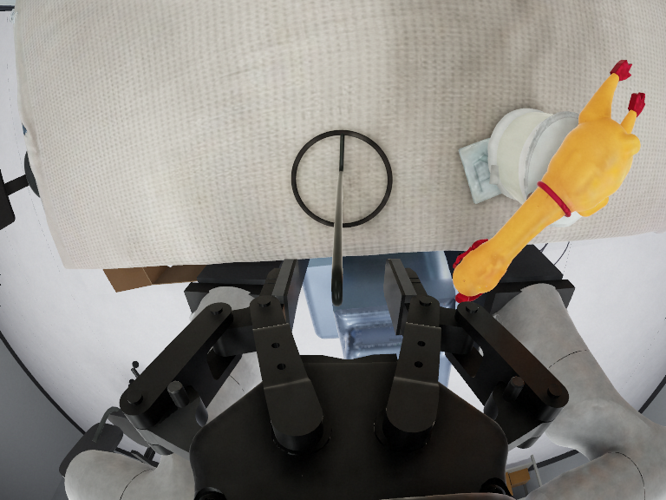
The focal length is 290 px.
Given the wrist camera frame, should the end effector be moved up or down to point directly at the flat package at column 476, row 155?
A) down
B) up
B
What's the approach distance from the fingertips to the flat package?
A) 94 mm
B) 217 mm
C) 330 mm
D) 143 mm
B
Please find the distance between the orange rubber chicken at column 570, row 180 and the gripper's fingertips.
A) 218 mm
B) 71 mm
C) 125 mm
A
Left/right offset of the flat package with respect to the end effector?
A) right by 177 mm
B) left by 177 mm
A
